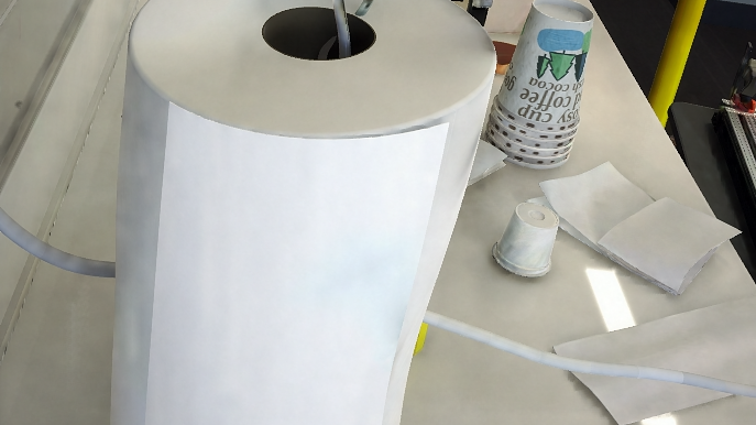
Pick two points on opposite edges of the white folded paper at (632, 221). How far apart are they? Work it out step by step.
Physical size ≈ 15.3 cm
Endpoints: (554, 179), (706, 262)
Size in pixels = √((706 − 554)² + (262 − 179)²) = 173 px
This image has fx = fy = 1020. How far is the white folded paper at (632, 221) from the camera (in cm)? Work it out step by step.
Depth = focal length × physical size ÷ size in pixels = 1020 × 15.3 ÷ 173 = 90.2 cm
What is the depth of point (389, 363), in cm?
43.1
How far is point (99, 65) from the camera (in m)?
0.997
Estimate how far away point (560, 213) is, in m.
0.913
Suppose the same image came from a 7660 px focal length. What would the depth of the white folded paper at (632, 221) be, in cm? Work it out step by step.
Depth = focal length × physical size ÷ size in pixels = 7660 × 15.3 ÷ 173 = 677.4 cm
